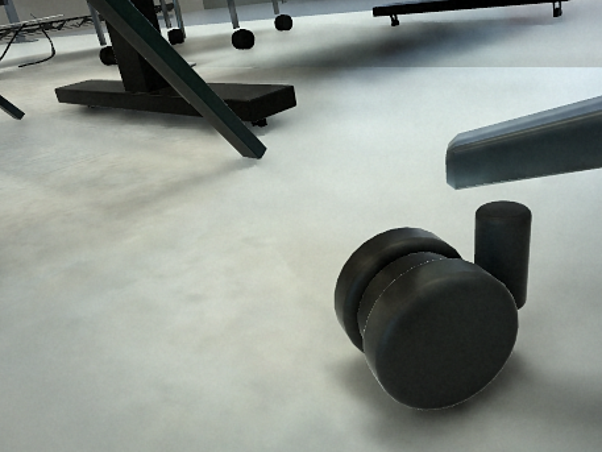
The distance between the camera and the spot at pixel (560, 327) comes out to 26.1 cm.
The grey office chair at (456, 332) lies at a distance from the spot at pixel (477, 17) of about 157.6 cm.
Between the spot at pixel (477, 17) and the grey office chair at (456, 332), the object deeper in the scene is the spot at pixel (477, 17).
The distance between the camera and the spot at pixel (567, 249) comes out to 32.5 cm.
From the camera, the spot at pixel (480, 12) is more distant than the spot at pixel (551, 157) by 150.9 cm.
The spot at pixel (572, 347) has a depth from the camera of 24.7 cm.
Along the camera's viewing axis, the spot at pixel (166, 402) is 25.3 cm out.
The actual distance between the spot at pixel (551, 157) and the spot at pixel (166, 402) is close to 19.4 cm.
